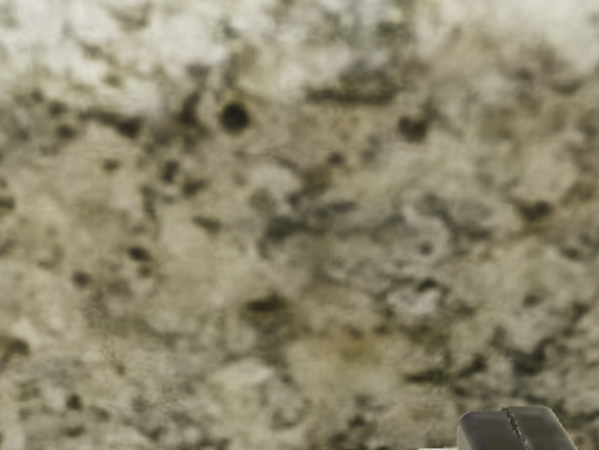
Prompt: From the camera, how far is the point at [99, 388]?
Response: 27.2 cm

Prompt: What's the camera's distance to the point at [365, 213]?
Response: 25.6 cm

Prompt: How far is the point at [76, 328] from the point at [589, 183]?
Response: 11.7 cm

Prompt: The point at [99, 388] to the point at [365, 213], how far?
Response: 7.5 cm

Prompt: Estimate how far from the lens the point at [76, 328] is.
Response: 26.5 cm

